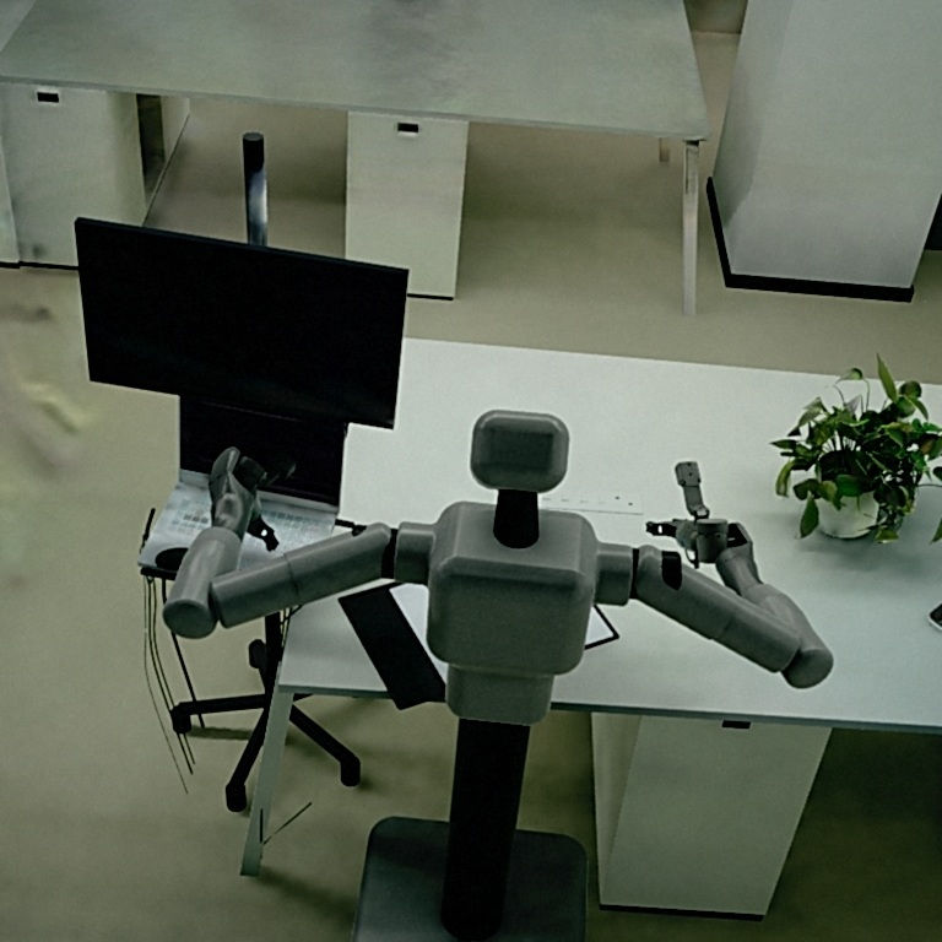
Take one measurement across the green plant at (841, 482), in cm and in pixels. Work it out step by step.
Real size ~ 38.4 cm
Endpoints: (798, 527), (920, 401)
Size in the image = sqrt((920 - 798)**2 + (527 - 401)**2) = 175 px
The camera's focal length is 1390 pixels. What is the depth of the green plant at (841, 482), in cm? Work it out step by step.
Distance = focal length * real size / size in the image = 1390 * 38.4 / 175 = 305.0 cm
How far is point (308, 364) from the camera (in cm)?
258.7
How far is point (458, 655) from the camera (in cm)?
224.0
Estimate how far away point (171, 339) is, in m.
2.58
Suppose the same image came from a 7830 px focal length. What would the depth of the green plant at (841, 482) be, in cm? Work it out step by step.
Distance = focal length * real size / size in the image = 7830 * 38.4 / 175 = 1718.1 cm
